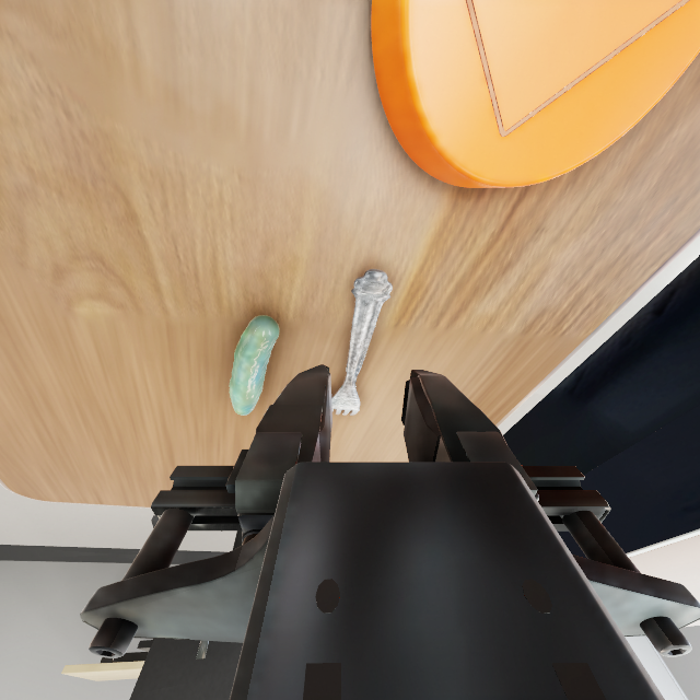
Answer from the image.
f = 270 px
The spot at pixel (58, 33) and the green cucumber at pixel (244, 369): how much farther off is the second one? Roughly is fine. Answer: That's about 6cm.
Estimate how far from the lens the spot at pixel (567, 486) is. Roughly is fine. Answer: Around 7cm.
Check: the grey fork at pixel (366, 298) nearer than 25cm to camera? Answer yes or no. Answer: Yes
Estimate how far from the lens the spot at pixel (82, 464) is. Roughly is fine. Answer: I'd say 22cm.
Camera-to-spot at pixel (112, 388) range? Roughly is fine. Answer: Around 17cm.
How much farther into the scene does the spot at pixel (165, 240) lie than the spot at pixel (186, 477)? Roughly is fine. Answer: It's 6cm farther away.
